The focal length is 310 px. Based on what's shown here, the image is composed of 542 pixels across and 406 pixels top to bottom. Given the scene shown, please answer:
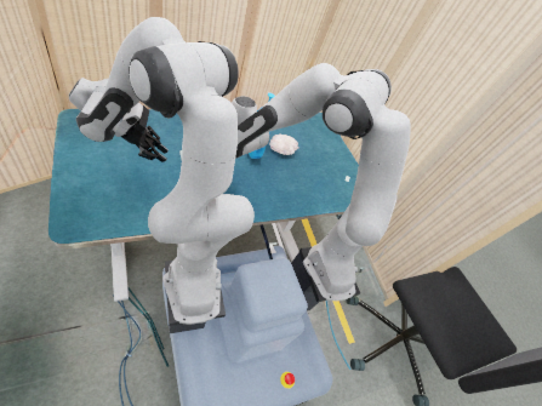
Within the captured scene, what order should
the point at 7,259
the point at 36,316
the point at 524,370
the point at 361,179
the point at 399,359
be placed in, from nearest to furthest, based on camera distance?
the point at 361,179 → the point at 524,370 → the point at 36,316 → the point at 7,259 → the point at 399,359

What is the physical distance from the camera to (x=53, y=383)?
50.13 inches

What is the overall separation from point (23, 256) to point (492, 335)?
2.355 metres

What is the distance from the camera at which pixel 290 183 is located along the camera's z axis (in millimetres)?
1410

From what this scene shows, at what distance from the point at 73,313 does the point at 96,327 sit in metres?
0.140

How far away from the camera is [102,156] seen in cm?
120.2

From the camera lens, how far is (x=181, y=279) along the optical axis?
2.870 feet

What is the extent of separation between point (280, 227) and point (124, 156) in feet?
3.831

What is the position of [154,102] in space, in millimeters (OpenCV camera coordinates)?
(-203, -176, 524)

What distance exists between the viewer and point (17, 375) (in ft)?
4.108

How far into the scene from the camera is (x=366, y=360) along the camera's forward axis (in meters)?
1.674

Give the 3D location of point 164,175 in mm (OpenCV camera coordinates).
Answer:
(-438, -115, 1235)

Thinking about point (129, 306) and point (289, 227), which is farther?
point (289, 227)

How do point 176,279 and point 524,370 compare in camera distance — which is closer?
point 176,279

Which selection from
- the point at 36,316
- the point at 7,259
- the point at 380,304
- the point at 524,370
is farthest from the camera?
the point at 380,304

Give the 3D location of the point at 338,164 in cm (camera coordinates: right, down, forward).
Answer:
(34.1, -19.7, 159.4)

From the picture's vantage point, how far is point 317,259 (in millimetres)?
1110

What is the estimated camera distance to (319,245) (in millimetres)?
1109

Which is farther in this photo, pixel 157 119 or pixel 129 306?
pixel 129 306

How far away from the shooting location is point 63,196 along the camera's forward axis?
1.047 metres

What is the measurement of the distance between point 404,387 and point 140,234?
1.629m

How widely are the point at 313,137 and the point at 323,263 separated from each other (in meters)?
0.819

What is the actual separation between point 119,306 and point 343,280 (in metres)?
1.169
